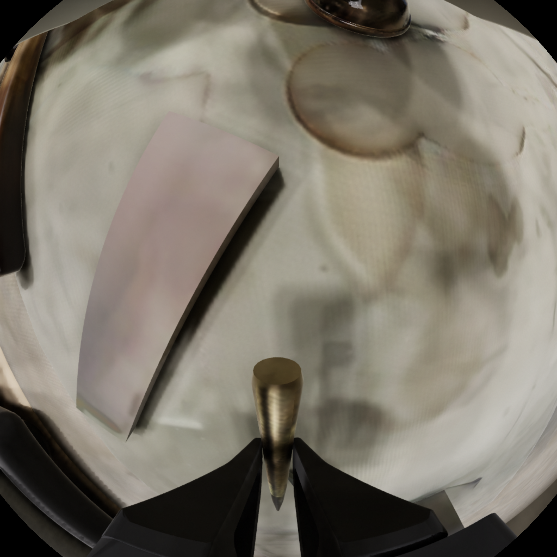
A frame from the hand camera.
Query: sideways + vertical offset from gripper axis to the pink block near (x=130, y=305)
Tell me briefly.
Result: Roughly 77 millimetres to the left and 61 millimetres up.
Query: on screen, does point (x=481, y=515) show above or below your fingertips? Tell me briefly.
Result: In the camera image, point (x=481, y=515) is below the fingertips.
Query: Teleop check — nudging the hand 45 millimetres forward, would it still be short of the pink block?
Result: no
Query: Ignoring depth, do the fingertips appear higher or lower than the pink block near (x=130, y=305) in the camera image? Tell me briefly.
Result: In the camera image, the fingertips appear lower than the pink block near (x=130, y=305).
